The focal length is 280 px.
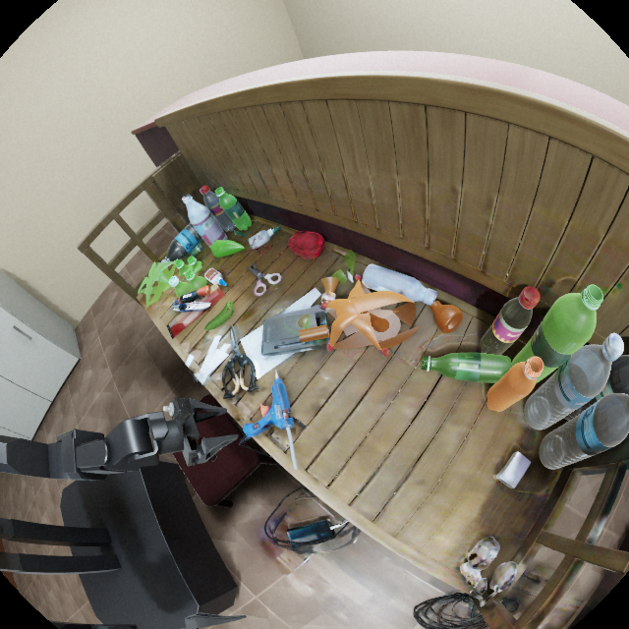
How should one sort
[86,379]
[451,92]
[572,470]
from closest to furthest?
[451,92]
[572,470]
[86,379]

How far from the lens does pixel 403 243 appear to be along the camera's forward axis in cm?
47.0

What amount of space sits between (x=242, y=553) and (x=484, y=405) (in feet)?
2.767

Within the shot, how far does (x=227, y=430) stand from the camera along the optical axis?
759mm

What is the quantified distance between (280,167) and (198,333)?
460mm

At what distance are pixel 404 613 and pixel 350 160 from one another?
1121mm

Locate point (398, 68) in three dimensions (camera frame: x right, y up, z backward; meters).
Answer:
(0.137, 0.402, -0.317)

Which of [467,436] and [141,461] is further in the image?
[467,436]

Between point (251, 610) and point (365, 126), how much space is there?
126.6 cm

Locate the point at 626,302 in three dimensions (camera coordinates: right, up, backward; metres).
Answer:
(0.408, 0.016, -0.199)

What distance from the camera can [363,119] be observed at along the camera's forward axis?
31.0 centimetres

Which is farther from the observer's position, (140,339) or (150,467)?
(140,339)

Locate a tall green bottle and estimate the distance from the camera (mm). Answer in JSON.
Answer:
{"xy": [578, 311], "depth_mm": 227}

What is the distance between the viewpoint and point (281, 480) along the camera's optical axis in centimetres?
76.6

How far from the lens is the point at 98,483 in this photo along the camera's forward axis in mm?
629

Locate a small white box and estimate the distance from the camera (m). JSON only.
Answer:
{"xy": [516, 470], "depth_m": 0.330}

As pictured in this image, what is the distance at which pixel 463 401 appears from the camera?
1.451ft

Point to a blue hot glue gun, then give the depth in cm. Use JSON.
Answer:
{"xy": [279, 395], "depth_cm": 51.5}

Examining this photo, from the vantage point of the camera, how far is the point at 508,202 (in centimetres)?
26.5

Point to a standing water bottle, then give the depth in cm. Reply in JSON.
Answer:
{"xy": [582, 370], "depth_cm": 23.2}

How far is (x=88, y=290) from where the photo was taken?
156.9cm
